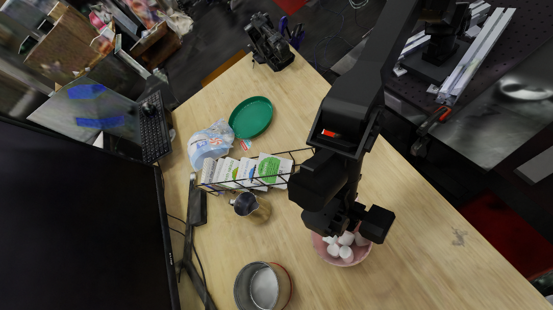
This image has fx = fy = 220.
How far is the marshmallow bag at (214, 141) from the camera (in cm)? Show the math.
Real size ~ 17.7 cm
Edge pixels: (188, 156), (233, 131)
Size in the image = sqrt((233 - 188)**2 + (156 - 131)**2) = 51 px
Depth = focal length * real size / size in the image = 220 * 17.7 / 51 = 76.4 cm
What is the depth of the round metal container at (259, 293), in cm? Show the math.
Real size ~ 13.7 cm
Edge pixels: (233, 290), (292, 290)
Size in the image = 292 - 233 = 59 px
Depth = focal length * real size / size in the image = 220 * 13.7 / 59 = 51.1 cm
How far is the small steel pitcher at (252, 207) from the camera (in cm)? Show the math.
Real size ~ 10.9 cm
Edge pixels: (235, 198), (269, 217)
Size in the image = sqrt((269 - 235)**2 + (217 - 198)**2) = 39 px
Depth = focal length * real size / size in the image = 220 * 10.9 / 39 = 61.5 cm
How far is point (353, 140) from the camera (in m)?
0.306
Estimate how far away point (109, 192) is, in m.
0.591
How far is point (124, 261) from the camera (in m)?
0.513
